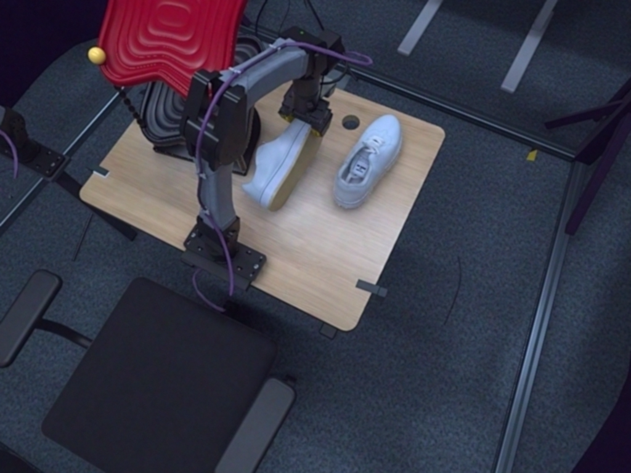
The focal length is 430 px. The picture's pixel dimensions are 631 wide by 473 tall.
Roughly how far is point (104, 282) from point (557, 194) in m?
1.807

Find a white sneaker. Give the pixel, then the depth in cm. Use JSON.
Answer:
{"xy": [283, 153], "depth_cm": 102.1}

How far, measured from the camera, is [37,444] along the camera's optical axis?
4.814 ft

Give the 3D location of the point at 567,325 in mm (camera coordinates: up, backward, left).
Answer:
(-316, -1532, -895)

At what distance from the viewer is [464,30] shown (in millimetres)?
2034

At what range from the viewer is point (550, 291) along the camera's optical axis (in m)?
1.535

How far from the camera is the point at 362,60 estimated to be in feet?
6.554

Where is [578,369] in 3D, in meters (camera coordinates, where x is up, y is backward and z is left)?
(-0.455, -1.478, -0.902)

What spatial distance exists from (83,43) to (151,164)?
4.615ft

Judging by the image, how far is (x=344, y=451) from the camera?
141.9 centimetres

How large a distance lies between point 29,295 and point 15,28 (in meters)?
1.428

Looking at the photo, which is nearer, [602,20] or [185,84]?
[185,84]

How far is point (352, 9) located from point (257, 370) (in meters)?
1.801

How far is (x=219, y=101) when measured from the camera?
0.706 meters

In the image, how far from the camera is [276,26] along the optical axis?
6.873ft

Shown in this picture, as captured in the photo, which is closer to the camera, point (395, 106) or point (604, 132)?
point (604, 132)

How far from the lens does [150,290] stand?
1.184 m

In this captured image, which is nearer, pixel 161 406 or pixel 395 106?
pixel 161 406
